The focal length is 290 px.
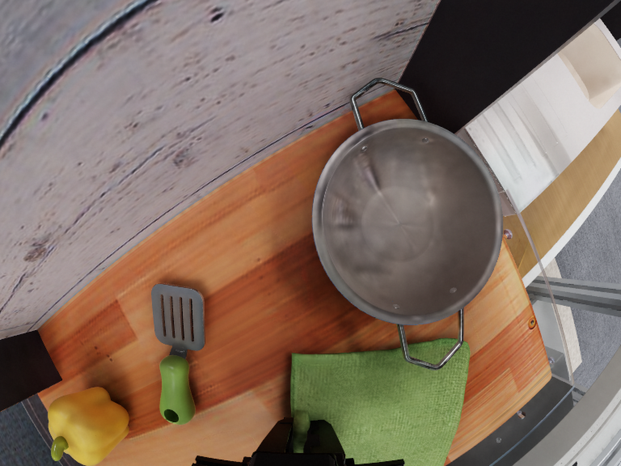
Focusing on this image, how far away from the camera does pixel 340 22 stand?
7.4 centimetres

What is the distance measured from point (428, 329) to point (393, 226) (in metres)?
0.06

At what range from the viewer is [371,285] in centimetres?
14.0

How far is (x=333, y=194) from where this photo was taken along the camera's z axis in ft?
0.45

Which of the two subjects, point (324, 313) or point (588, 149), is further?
point (588, 149)

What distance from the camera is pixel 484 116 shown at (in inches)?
5.34

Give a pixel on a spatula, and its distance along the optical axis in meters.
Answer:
(182, 404), 0.131 meters

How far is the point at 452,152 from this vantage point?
13.1 centimetres

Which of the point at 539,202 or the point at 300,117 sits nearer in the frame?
the point at 300,117

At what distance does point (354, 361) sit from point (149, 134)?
0.14 meters

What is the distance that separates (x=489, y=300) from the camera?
0.15m

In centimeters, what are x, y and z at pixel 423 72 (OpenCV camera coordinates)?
(5.8, -8.2, 12.3)

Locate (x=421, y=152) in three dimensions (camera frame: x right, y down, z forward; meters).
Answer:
(0.059, -0.043, 0.141)

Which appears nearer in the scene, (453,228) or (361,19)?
(361,19)

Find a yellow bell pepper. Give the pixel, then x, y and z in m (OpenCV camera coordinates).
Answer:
(85, 421), at (-0.130, 0.108, 0.102)

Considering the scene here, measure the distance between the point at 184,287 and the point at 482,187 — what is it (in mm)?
166

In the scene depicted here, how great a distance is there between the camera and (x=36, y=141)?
44 mm

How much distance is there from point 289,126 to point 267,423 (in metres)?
0.17

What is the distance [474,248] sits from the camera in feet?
0.44

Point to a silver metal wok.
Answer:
(420,218)
